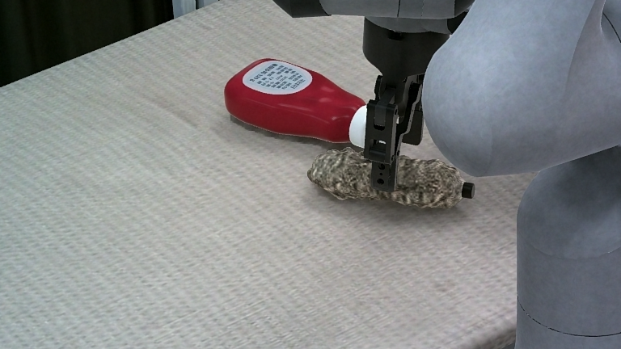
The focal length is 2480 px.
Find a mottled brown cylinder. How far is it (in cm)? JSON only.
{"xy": [341, 176], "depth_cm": 223.9}
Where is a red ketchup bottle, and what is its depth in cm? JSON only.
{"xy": [274, 81], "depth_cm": 235.3}
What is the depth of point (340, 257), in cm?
218.5
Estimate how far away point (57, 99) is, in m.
2.43
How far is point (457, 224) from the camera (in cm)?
221.9
